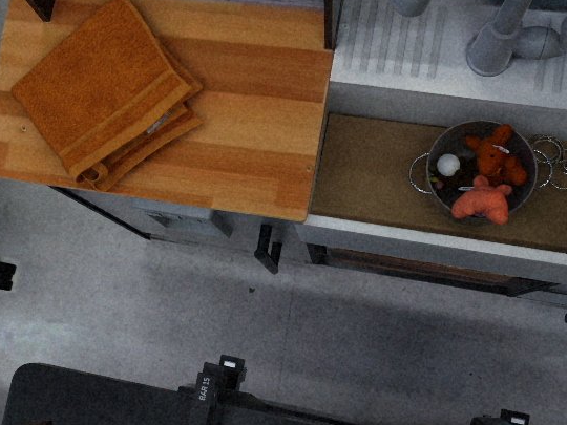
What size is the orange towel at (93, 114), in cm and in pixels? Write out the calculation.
Real size ≈ 17.4 cm
Edges: (52, 151), (167, 50)
Size in pixels = √((167 − 52)² + (151 − 50)²) = 153 px
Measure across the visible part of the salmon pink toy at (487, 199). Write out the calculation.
Real size ≈ 4.6 cm
Edges: (460, 195), (506, 202)
Size in pixels = √((506 − 460)² + (202 − 195)²) = 47 px
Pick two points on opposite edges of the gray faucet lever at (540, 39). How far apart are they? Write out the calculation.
Real size ≈ 3.4 cm
Edges: (537, 26), (545, 59)
Size in pixels = √((545 − 537)² + (59 − 26)²) = 34 px
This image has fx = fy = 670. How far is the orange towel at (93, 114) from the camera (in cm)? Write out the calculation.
Depth = focal length × real size ÷ size in pixels = 670 × 17.4 ÷ 153 = 76.2 cm
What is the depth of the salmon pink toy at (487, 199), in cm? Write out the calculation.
Depth = focal length × real size ÷ size in pixels = 670 × 4.6 ÷ 47 = 65.6 cm
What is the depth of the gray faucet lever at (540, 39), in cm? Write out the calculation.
Depth = focal length × real size ÷ size in pixels = 670 × 3.4 ÷ 34 = 67.0 cm
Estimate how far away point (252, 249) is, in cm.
122.4
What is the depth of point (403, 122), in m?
0.840
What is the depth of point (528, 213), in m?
0.782
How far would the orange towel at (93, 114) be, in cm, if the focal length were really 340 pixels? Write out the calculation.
Depth = focal length × real size ÷ size in pixels = 340 × 17.4 ÷ 153 = 38.7 cm
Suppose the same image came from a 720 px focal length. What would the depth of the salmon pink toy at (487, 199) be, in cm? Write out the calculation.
Depth = focal length × real size ÷ size in pixels = 720 × 4.6 ÷ 47 = 70.5 cm
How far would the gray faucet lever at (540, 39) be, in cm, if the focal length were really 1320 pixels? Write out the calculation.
Depth = focal length × real size ÷ size in pixels = 1320 × 3.4 ÷ 34 = 132.0 cm
